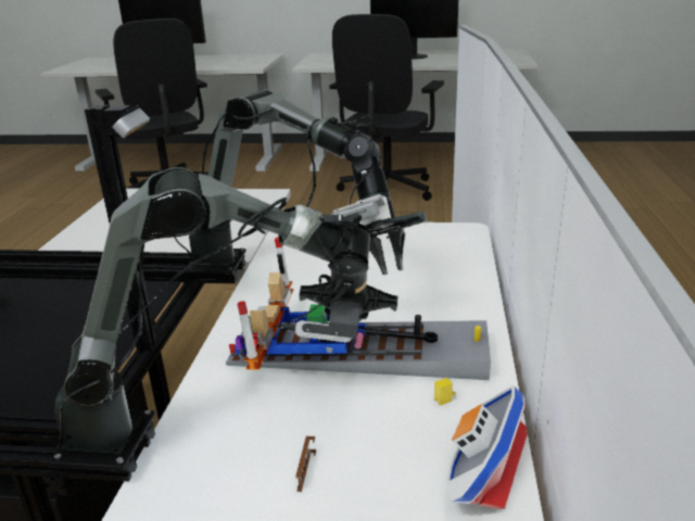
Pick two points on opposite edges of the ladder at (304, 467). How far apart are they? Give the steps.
Physical span ~ 8.7 cm
Edge pixels: (298, 491), (313, 436)
Span in the image = sqrt((313 - 298)**2 + (491 - 436)**2) = 57 px
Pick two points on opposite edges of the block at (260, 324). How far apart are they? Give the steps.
Physical span ~ 6.6 cm
Edge pixels: (255, 310), (268, 345)
Span in the image = sqrt((268 - 255)**2 + (345 - 310)**2) = 37 px
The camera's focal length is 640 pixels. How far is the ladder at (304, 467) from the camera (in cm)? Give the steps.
Depth = focal length * physical span / span in the image = 640 * 8.7 / 57 = 97.7 cm
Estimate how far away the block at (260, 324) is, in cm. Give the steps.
Depth = focal length * physical span / span in the image = 640 * 6.6 / 37 = 114.2 cm
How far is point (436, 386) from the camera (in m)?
1.065
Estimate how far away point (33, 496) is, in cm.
109.2
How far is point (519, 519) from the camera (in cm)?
85.4
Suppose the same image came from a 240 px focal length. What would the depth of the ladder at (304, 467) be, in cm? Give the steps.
Depth = focal length * physical span / span in the image = 240 * 8.7 / 57 = 36.6 cm
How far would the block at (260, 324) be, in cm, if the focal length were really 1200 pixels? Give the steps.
Depth = focal length * physical span / span in the image = 1200 * 6.6 / 37 = 214.1 cm
